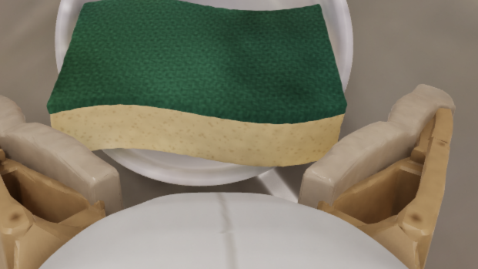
TCP lateral offset to point 426,24: Right: 127 millimeters.
fingertip advance needed to reach point 426,24: 86 millimeters.
